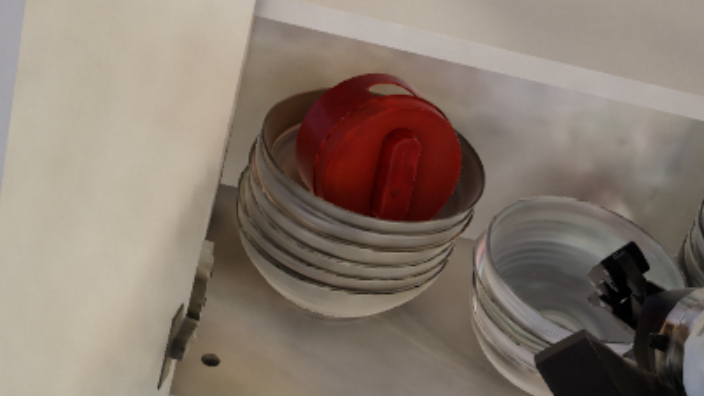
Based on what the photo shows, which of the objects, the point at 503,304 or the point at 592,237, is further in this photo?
the point at 592,237

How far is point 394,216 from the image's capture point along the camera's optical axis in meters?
1.289

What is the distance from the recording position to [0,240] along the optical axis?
2.321ft

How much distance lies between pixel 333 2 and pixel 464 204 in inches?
12.12

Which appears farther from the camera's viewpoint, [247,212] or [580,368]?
[247,212]

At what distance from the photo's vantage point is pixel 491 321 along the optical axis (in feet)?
4.236

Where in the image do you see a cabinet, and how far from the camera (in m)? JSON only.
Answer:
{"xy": [62, 225], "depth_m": 0.791}

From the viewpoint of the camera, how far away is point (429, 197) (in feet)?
4.293

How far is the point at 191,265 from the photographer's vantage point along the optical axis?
45.06 inches

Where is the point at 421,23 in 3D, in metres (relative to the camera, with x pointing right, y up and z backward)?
(0.045, 0.113, -1.060)

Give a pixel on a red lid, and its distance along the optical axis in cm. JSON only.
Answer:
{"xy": [349, 144], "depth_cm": 125.4}

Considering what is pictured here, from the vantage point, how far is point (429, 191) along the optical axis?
4.285 ft

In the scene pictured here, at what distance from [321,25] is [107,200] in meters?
0.252

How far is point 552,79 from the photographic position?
3.500 ft

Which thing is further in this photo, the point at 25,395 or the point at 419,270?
the point at 419,270

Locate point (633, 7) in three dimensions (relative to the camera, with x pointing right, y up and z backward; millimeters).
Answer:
(198, 134, -1148)

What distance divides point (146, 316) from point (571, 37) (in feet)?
1.100

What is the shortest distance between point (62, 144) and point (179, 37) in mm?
157

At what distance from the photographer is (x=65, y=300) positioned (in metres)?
0.848
